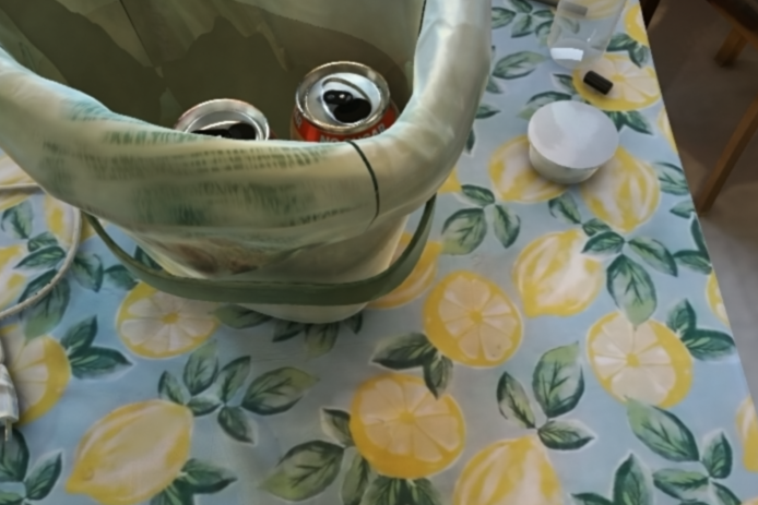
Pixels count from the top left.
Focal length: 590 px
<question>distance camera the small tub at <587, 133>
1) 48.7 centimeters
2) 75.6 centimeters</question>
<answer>1) 48.7 centimeters</answer>
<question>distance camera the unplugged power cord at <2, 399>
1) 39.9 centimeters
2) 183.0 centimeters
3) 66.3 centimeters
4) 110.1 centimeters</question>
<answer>1) 39.9 centimeters</answer>
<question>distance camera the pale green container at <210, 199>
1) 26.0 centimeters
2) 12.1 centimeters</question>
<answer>1) 26.0 centimeters</answer>
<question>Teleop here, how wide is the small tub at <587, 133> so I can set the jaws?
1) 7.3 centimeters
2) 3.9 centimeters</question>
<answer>1) 7.3 centimeters</answer>
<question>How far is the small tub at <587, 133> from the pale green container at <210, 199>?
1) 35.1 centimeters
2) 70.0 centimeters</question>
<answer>1) 35.1 centimeters</answer>
